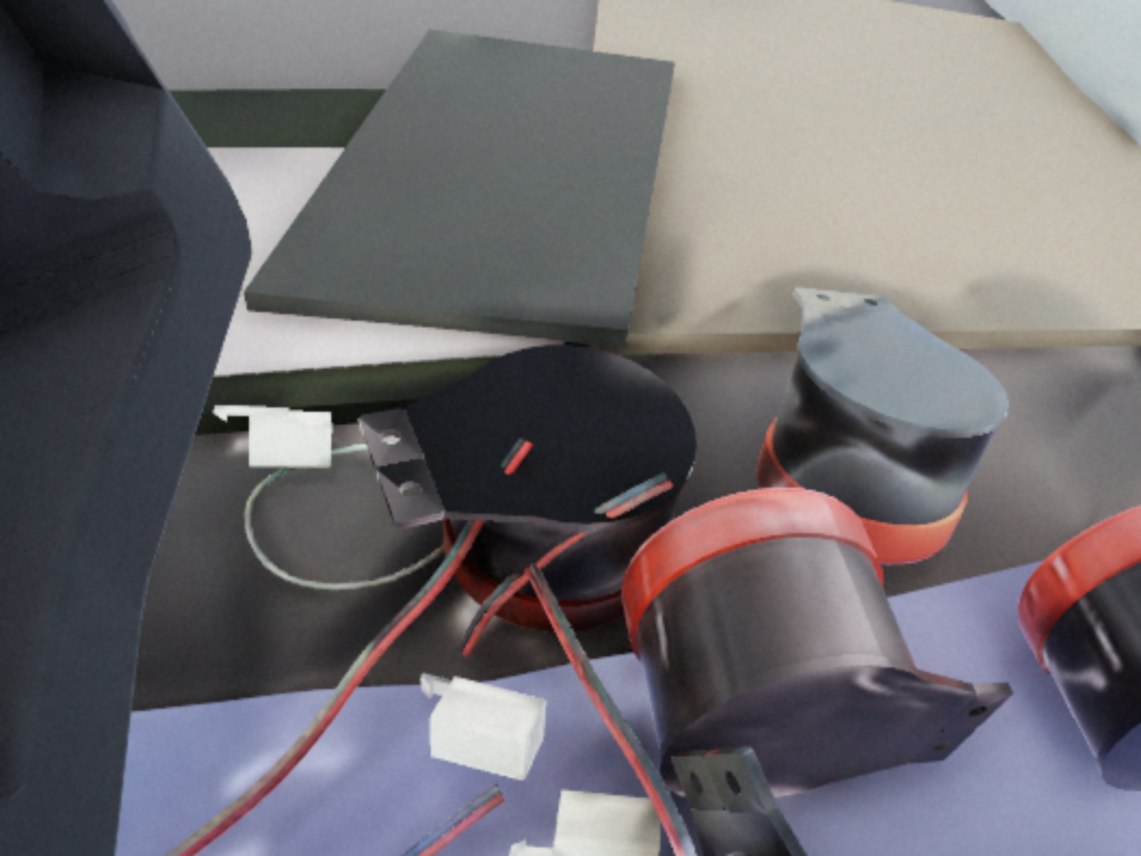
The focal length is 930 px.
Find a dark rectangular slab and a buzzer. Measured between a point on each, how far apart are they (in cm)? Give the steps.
Dark rectangular slab: at (516, 211), depth ≈ 28.5 cm
Buzzer: at (761, 571), depth ≈ 16.3 cm
Gap in the image plane ≈ 11.6 cm
Depth gap = 28.5 - 16.3 = 12.2 cm
Straight-line distance = sqrt(gap in the image plane^2 + depth gap^2) = sqrt(11.6^2 + 12.2^2) = 16.8 cm
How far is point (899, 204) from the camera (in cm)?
34.3
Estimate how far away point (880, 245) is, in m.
0.321
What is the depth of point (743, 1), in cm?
45.6
